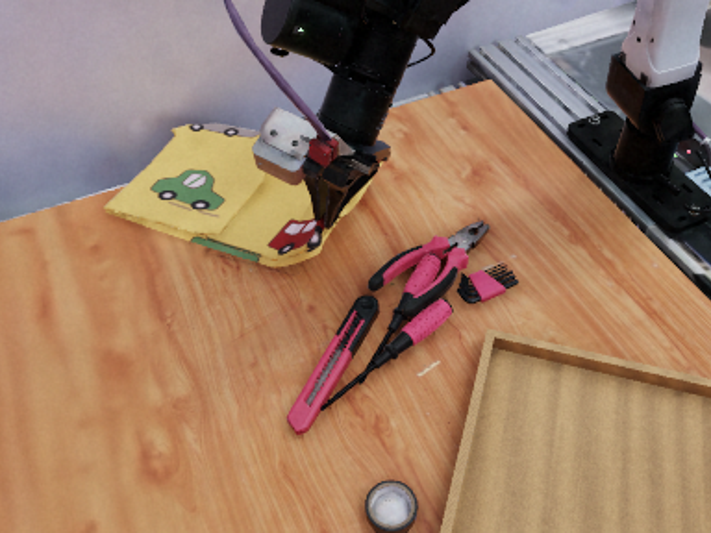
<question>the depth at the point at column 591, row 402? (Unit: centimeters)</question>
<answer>63.3 centimeters</answer>
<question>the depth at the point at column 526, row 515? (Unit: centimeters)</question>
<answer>56.9 centimeters</answer>
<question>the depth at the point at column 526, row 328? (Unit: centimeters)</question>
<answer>69.7 centimeters</answer>
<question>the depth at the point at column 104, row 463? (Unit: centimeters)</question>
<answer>61.6 centimeters</answer>
